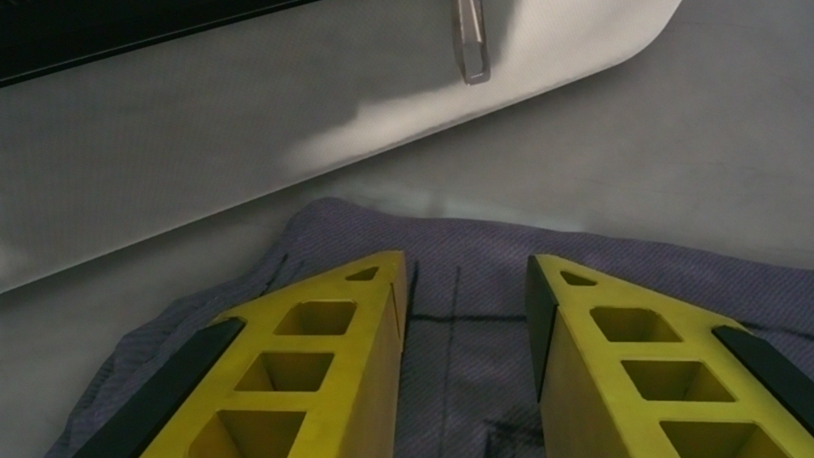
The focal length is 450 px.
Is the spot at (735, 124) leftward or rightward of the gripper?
Right, that's it.
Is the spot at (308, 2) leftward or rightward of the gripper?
Left, that's it.
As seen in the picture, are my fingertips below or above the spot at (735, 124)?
In the picture, the fingertips are below the spot at (735, 124).
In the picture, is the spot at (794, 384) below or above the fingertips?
In the picture, the spot at (794, 384) is below the fingertips.
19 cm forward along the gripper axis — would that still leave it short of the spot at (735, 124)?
no
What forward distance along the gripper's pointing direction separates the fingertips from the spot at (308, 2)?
About 2.2 cm along the axis.
